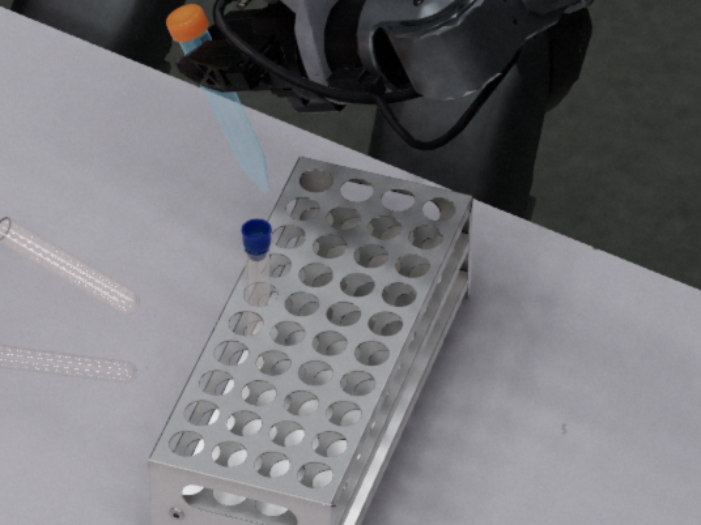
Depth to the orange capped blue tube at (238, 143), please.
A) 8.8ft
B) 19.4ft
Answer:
A) 8.8ft
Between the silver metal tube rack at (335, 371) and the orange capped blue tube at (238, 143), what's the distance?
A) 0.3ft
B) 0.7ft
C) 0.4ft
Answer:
C) 0.4ft
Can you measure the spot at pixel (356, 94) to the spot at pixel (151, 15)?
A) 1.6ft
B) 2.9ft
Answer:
A) 1.6ft
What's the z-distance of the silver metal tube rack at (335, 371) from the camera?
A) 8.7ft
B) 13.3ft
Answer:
A) 8.7ft
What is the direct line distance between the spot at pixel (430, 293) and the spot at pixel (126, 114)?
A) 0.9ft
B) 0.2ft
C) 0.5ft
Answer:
A) 0.9ft
